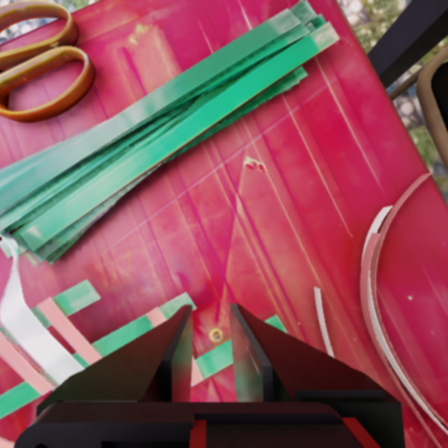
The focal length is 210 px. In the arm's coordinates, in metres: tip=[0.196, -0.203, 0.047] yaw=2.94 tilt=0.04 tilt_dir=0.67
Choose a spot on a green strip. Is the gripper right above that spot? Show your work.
Green strip: pixel (250, 61)
Spot straight below the gripper: (212, 299)
Gap right in the image ≈ 0.031 m
Gap up in the image ≈ 0.193 m
Image right, in the arm's axes = (cos(yaw), sin(yaw)) = (cos(2.94), sin(2.94)) = (-0.980, 0.200)
Image up, in the arm's axes = (-sin(yaw), cos(yaw)) = (-0.200, -0.980)
Move = gap right × image right + gap up × image up = 0.031 × (-0.980, 0.200) + 0.193 × (-0.200, -0.980) = (-0.069, -0.183) m
Goal = tip + move = (0.196, -0.203) + (-0.069, -0.183) = (0.127, -0.386) m
Length of the move = √((-0.069)² + (-0.183)²) = 0.196 m
Lined up (within 0.02 m)? 0.196 ≥ 0.02, so no
